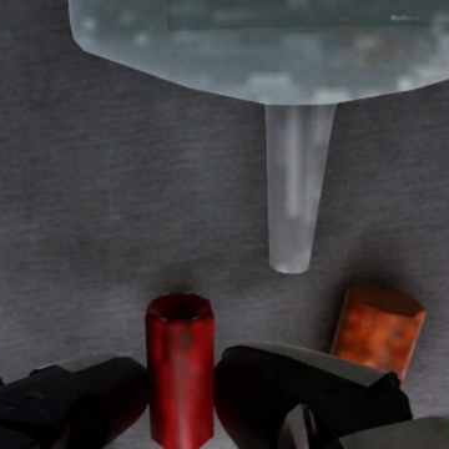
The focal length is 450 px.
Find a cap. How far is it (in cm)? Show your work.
Pixel: (177, 359)
Edge pixels: (147, 371), (214, 371)
Size in the image = 214 − 147 = 67 px
Actual size ≈ 1.7 cm
Depth = focal length × actual size ÷ size in the image = 450 × 1.7 ÷ 67 = 11.4 cm
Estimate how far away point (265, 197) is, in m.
0.137
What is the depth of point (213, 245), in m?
0.142
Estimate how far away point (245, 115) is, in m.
0.129
